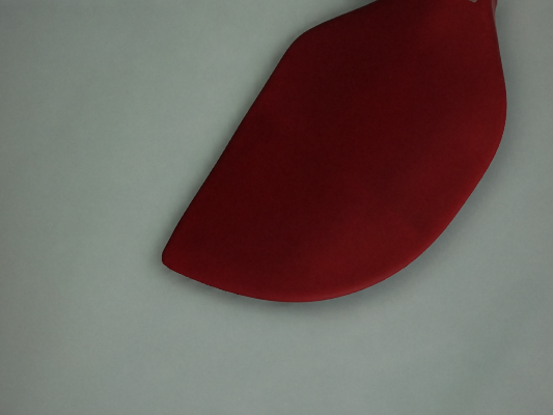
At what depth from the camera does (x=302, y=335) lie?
0.577 m

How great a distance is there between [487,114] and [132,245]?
0.299 ft

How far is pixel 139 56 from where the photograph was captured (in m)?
0.640

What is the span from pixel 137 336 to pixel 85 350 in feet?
0.041

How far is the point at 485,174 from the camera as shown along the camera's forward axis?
23.76 inches

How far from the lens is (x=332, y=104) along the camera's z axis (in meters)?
0.614

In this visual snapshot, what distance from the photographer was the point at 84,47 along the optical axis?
2.112ft

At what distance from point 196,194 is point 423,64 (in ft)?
0.213

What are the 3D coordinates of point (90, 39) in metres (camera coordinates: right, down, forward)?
(-0.048, -0.043, 0.645)

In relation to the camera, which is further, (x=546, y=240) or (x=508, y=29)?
(x=508, y=29)

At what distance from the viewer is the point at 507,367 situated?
566mm

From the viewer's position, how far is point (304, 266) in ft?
1.916

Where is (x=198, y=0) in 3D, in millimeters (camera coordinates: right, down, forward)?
(-20, -54, 651)

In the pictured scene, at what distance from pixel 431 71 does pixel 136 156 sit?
7.5 centimetres

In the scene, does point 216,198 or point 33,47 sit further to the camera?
point 33,47

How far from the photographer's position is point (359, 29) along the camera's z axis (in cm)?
63.0

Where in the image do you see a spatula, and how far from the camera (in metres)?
(355,170), 0.599 metres
